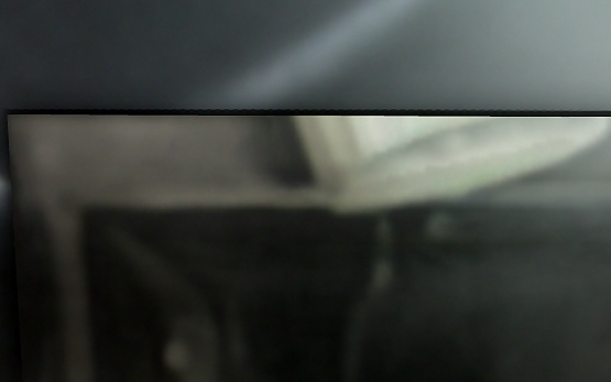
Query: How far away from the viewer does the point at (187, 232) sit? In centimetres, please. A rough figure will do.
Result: roughly 9cm
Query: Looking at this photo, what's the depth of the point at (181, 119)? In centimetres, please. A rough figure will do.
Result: roughly 9cm
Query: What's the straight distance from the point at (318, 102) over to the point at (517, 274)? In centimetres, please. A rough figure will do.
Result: roughly 3cm
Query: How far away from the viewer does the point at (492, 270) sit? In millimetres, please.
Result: roughly 93mm
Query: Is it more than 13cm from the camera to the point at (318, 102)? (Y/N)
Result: N
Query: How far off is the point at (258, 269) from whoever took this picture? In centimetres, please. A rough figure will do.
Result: roughly 9cm
